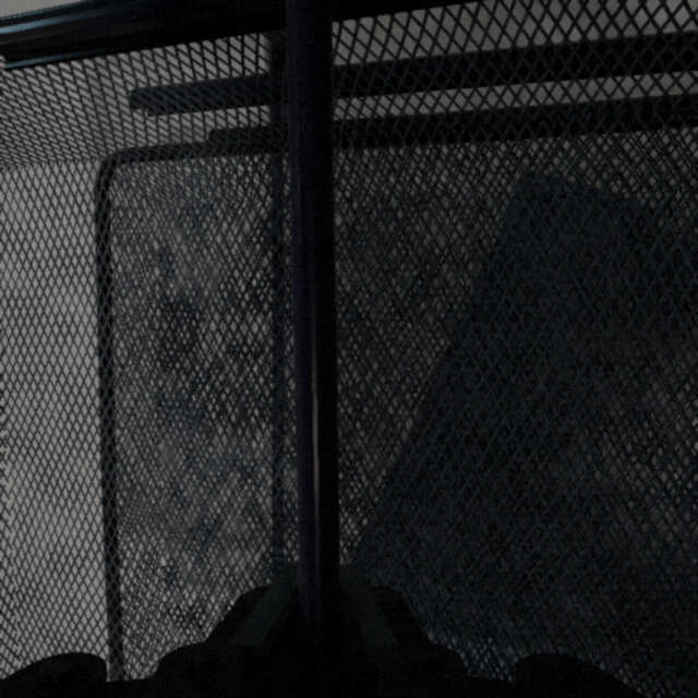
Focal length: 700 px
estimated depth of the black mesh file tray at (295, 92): 4.2 in
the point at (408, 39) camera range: 14.0 in
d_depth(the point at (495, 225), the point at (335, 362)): 2.4 in
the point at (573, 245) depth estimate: 6.6 in
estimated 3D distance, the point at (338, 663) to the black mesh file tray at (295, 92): 3.7 in
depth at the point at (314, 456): 4.4 in
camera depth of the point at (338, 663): 4.7 in
